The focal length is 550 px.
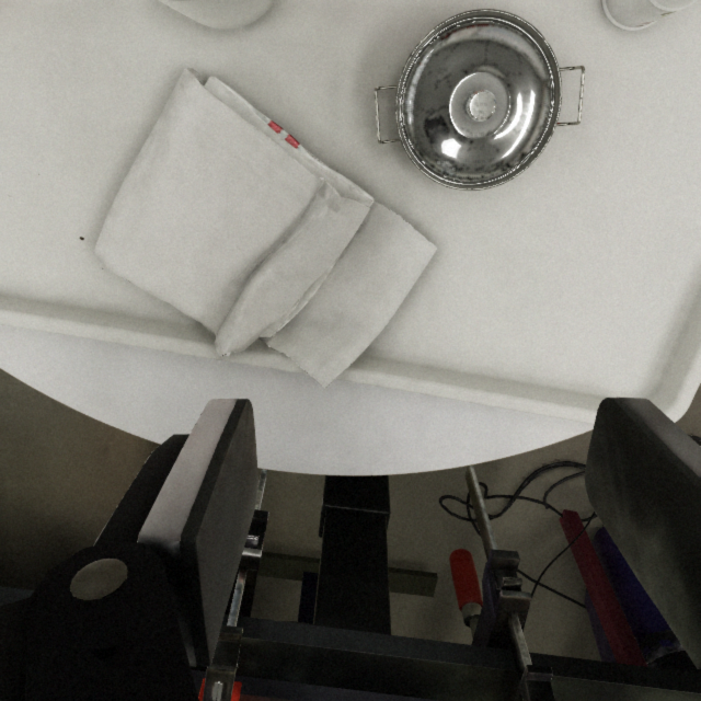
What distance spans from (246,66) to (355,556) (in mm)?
445

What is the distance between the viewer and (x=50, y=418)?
1346 mm

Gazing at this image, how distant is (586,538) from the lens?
132.5cm

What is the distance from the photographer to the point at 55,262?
1.361 feet

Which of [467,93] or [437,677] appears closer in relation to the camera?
[467,93]

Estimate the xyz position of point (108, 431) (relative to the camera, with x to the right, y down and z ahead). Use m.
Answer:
(-0.596, 0.199, 1.356)

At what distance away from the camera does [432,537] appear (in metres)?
1.462

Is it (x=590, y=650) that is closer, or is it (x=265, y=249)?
(x=265, y=249)

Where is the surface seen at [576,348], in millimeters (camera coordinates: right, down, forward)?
(178, -1, 433)

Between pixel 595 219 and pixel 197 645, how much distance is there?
39.8 cm

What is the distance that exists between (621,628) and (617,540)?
1241 millimetres

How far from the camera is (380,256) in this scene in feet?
1.310

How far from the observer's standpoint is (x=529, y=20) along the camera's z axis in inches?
13.52

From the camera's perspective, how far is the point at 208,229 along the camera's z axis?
0.377 metres

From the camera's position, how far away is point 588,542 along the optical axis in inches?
51.66

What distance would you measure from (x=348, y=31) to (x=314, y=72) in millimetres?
32

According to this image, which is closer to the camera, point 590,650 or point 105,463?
point 105,463
